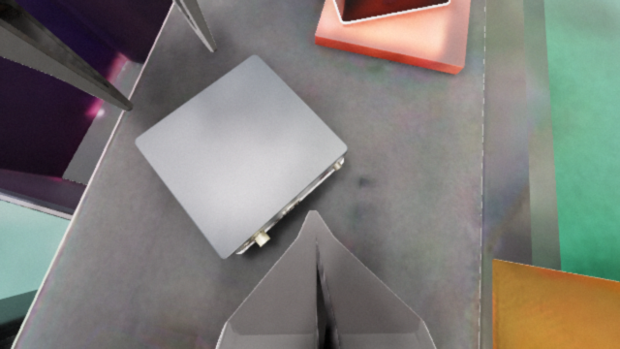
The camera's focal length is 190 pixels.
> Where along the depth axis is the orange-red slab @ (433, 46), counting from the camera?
17.3 centimetres.
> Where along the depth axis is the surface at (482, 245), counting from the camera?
14.7 centimetres.
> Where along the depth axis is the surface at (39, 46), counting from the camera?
9.1 centimetres.
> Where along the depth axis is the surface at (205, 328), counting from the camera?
13.4 centimetres.
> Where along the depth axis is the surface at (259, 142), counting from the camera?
13.2 centimetres.
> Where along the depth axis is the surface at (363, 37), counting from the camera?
17.4 centimetres.
